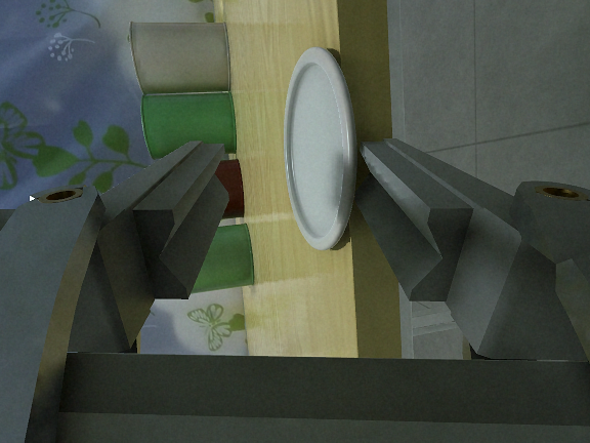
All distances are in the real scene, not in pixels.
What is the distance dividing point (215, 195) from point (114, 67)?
2.174 feet

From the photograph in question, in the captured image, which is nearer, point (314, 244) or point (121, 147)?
point (314, 244)

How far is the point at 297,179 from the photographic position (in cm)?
17.4

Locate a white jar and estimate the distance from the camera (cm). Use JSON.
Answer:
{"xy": [186, 46], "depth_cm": 44.0}

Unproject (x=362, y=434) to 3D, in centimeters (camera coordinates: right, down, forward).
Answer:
(0.4, 1.4, 2.1)

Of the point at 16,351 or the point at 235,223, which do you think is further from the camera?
the point at 235,223

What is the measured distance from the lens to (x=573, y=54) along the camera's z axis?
711mm

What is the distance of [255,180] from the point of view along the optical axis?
347 millimetres

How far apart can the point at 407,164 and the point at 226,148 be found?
1.518 ft

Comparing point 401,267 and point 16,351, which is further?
point 401,267

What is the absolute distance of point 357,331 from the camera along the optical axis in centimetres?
12.8

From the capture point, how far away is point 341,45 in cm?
11.4

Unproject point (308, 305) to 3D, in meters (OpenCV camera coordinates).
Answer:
(0.008, 0.051, 0.190)

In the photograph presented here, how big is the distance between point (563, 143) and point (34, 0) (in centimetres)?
116.2

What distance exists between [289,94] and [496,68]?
3.172 ft

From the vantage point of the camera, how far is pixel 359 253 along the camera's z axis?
12.4 cm

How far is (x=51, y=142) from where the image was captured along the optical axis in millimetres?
588

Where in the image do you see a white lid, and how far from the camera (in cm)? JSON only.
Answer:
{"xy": [323, 129], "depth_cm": 12.9}

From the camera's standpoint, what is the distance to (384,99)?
0.397ft
